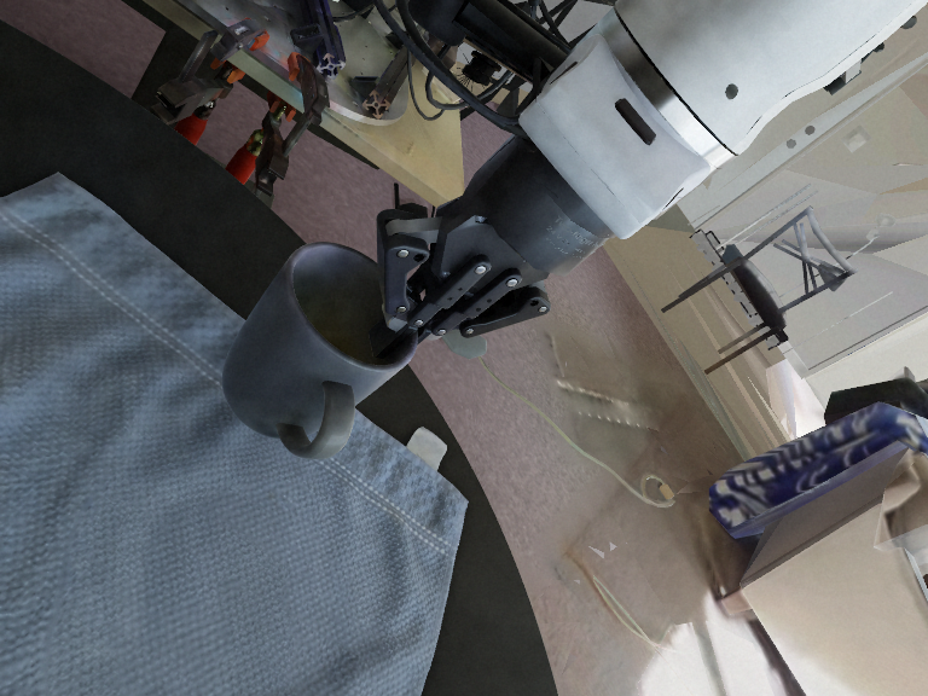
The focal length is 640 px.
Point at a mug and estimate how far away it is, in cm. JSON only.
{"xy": [313, 344], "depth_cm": 33.6}
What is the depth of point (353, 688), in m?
0.392
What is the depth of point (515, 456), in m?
1.933
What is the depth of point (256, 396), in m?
0.372
